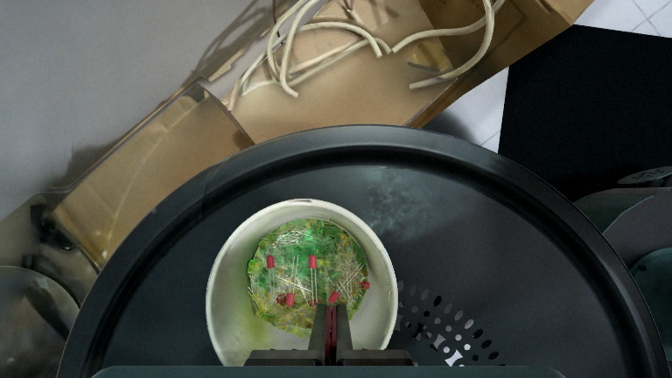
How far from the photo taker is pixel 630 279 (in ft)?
0.904

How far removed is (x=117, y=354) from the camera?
0.930 feet

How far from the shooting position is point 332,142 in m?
0.276

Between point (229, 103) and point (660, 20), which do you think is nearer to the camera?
point (229, 103)

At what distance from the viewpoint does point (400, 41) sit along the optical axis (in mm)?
434

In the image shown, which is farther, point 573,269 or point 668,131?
point 668,131

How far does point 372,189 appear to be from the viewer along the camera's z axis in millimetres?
287

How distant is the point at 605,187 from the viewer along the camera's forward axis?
107.6 centimetres

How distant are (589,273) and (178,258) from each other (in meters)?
0.326

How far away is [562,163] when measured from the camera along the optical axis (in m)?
1.077

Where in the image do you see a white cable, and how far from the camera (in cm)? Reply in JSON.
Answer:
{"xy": [487, 17], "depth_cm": 32.7}

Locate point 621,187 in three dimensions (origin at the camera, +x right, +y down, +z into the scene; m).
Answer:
(0.802, -0.004, 1.008)

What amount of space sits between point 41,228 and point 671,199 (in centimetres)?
121.7

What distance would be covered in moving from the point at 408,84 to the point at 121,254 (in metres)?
0.344

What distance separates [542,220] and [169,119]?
1.754 ft

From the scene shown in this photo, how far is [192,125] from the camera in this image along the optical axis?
57.2 cm

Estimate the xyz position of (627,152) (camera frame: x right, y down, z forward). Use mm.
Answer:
(877, -109, 1078)

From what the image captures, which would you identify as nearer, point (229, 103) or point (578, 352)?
point (578, 352)
